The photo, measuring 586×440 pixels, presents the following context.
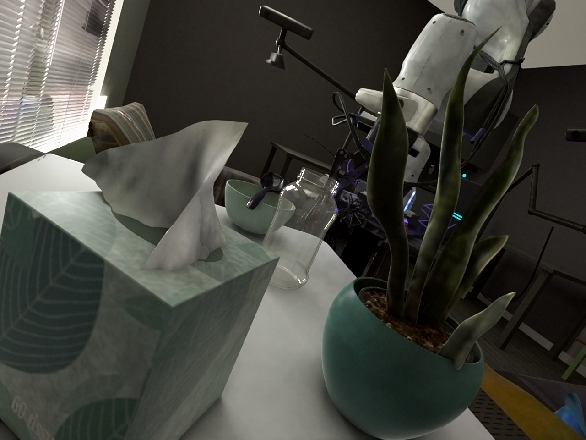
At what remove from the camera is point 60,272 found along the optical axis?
0.519 feet

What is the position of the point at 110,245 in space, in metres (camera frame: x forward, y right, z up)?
(0.159, -0.087, -0.012)

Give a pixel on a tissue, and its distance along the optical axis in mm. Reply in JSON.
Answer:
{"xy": [155, 183], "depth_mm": 211}

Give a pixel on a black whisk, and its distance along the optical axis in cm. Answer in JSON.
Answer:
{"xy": [352, 211], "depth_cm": 66.2}

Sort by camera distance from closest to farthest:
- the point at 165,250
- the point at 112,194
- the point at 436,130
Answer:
the point at 165,250, the point at 112,194, the point at 436,130

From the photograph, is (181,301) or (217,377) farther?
(217,377)

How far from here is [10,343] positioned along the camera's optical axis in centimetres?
17.9

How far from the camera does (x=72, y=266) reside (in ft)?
0.507

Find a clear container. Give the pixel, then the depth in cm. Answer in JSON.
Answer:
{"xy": [301, 208], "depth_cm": 44.4}

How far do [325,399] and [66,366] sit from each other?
0.226 m

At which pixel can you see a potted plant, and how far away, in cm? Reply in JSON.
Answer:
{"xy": [388, 353], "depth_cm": 25.4}

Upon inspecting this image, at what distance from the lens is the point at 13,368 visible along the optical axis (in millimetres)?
180

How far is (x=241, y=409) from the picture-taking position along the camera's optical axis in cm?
26.3

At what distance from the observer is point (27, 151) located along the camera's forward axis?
4.063 ft

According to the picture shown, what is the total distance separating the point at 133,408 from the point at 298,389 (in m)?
0.192

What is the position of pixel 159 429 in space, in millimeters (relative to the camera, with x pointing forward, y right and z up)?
(182, -73, -115)

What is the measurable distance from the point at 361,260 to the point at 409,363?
87.2cm

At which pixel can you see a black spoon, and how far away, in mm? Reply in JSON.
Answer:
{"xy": [267, 181], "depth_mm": 766}

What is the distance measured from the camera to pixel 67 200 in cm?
18.3

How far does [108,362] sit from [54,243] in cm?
6.2

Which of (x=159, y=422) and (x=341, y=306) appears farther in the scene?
(x=341, y=306)

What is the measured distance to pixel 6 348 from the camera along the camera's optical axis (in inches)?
7.12
